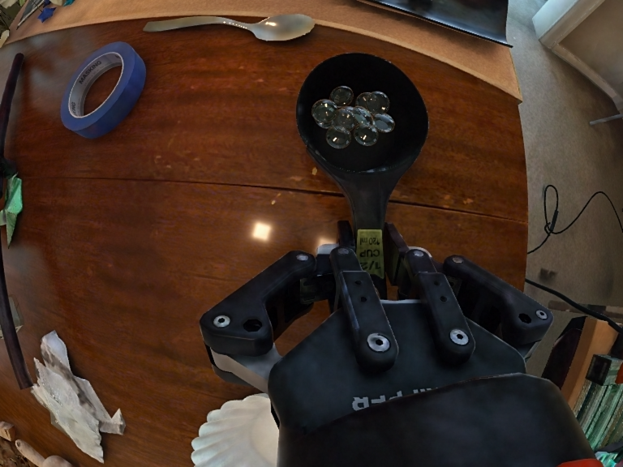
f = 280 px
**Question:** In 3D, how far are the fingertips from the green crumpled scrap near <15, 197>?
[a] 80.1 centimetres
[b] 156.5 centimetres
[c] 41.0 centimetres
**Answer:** [c] 41.0 centimetres

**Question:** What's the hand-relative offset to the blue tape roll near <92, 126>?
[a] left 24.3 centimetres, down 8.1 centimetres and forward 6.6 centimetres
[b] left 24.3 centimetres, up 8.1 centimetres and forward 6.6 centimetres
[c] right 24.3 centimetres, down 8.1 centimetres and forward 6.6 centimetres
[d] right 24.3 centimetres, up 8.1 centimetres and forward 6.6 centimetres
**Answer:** [b] left 24.3 centimetres, up 8.1 centimetres and forward 6.6 centimetres

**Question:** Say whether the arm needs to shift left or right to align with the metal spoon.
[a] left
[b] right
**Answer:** [a] left

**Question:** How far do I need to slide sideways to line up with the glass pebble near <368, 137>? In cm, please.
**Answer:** Right 0.6 centimetres

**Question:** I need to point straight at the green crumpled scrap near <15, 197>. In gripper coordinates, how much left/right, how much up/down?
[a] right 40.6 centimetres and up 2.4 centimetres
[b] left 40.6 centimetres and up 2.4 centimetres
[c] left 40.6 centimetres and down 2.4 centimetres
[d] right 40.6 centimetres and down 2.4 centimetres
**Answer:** [b] left 40.6 centimetres and up 2.4 centimetres

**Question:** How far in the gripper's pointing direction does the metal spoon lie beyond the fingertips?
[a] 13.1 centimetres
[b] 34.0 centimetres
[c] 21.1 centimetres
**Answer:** [a] 13.1 centimetres

